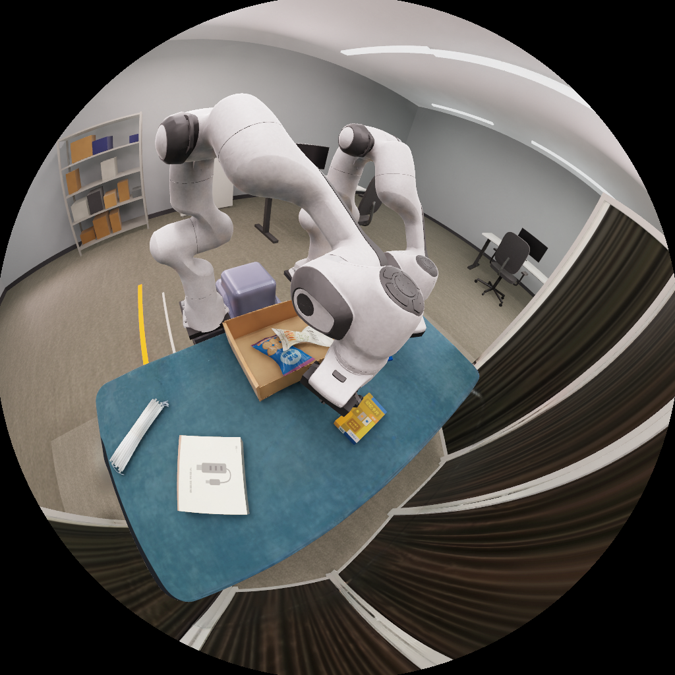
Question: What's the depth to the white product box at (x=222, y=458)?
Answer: 47.4 cm.

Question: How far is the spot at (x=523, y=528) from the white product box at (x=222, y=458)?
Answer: 75.1 cm.

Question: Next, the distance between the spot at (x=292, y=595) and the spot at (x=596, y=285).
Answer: 178.6 cm.

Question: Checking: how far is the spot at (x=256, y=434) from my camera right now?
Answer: 58.4 cm.

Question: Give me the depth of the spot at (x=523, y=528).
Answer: 29.6 cm.

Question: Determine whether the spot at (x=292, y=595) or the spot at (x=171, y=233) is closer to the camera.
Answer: The spot at (x=171, y=233).

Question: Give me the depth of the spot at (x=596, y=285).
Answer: 50.4 cm.

